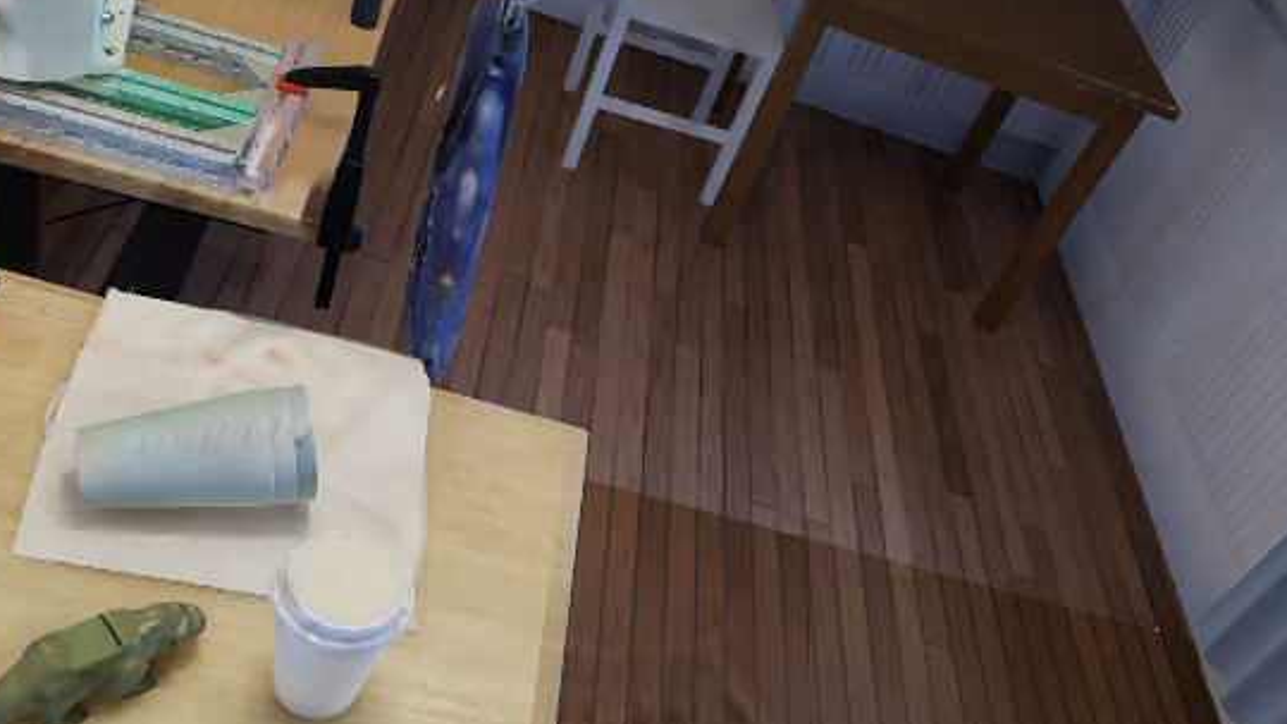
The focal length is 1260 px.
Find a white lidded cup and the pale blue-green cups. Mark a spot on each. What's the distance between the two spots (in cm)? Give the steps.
White lidded cup: pixel (311, 696), depth ≈ 83.0 cm
Pale blue-green cups: pixel (251, 467), depth ≈ 90.5 cm
Offset in the image plane ≈ 15.8 cm
Depth offset = 90.5 − 83.0 = 7.5 cm
Distance = √(offset in the image plane² + depth offset²) = √(15.8² + 7.5²) = 17.5 cm
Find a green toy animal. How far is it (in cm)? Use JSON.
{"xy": [44, 672], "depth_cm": 76.0}
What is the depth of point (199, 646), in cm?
86.6
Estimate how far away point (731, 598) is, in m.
2.291
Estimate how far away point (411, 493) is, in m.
1.024
